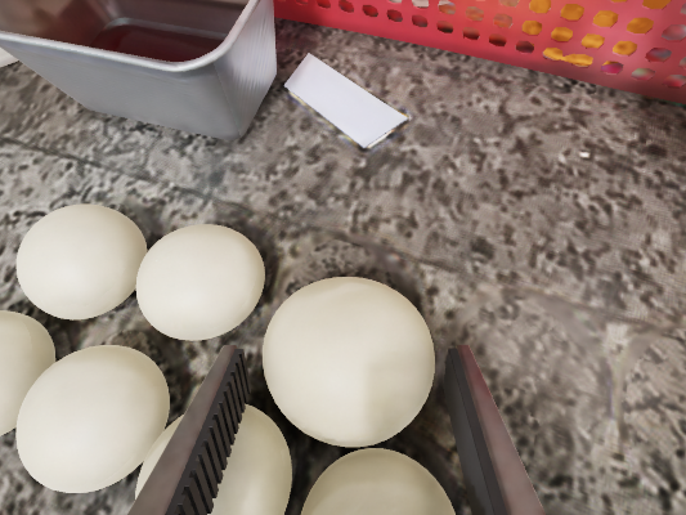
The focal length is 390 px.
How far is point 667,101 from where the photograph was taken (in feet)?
0.659

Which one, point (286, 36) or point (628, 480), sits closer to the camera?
point (628, 480)

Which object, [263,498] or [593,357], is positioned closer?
[263,498]

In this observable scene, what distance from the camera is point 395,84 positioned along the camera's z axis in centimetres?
22.8

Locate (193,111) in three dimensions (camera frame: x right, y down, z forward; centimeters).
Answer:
(-7.5, -7.3, 19.9)

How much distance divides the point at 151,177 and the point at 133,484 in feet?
0.496

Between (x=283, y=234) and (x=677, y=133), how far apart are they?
0.212 m

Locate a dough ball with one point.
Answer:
(354, 363)

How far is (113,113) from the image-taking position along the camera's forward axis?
23.7 centimetres

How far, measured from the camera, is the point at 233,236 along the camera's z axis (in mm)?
171

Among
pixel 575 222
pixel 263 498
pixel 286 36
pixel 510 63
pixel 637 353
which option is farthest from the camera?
pixel 286 36

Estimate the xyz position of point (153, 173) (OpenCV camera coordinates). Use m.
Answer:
(-0.105, -0.047, 0.223)

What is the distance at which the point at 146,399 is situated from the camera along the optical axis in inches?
5.89

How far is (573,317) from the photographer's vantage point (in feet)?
0.536

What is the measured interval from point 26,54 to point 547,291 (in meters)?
0.272

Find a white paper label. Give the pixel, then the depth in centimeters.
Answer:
(333, 88), 23.0 centimeters

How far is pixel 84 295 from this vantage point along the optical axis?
0.169 metres

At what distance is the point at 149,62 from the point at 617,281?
22.1 centimetres

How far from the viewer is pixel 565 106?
0.681ft
